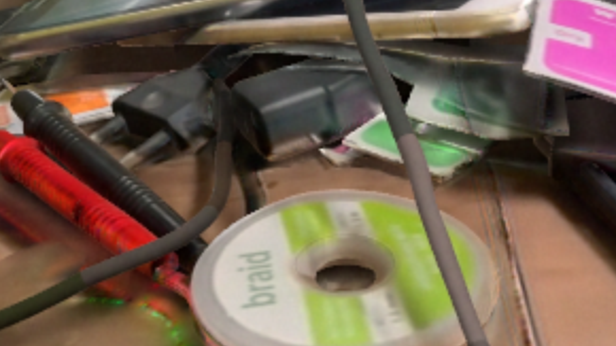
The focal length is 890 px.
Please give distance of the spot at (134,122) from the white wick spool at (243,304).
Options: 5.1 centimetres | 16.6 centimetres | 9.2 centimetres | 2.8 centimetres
9.2 centimetres
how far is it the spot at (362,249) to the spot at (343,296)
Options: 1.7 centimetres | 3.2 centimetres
1.7 centimetres
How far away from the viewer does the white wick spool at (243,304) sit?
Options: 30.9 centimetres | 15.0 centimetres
15.0 centimetres
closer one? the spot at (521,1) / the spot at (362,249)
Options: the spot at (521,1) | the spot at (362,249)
the spot at (362,249)
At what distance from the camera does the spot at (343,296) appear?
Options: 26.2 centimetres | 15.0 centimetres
15.0 centimetres
